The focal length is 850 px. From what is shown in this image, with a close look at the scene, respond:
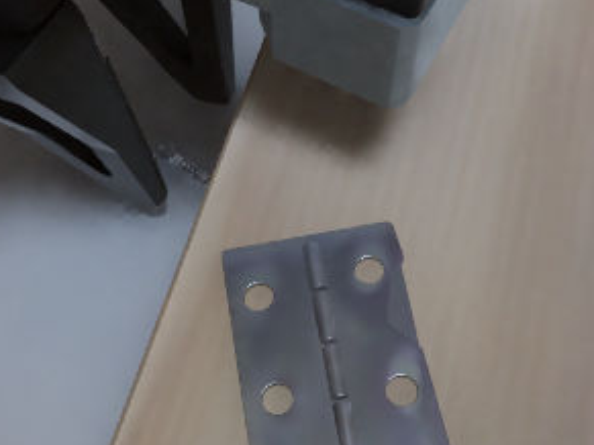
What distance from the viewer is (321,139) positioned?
171 millimetres

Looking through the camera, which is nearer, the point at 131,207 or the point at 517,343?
the point at 517,343

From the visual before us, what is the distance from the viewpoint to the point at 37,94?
0.16 m

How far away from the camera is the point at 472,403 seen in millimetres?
143

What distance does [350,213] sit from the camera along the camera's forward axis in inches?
6.39

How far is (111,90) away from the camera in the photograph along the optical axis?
0.18 m

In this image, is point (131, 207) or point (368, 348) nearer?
point (368, 348)

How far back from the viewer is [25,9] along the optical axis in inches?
6.08

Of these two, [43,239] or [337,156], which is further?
[43,239]

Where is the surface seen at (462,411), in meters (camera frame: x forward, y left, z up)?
(0.142, -0.028, -0.032)

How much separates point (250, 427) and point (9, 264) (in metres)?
0.12

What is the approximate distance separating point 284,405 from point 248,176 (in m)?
0.05

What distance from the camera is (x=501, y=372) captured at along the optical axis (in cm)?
14.5

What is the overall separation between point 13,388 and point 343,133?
112mm

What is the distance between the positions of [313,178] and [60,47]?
0.05m

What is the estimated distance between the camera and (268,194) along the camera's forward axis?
6.54 inches

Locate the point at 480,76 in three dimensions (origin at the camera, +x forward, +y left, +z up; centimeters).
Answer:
(17.5, -3.8, 3.0)
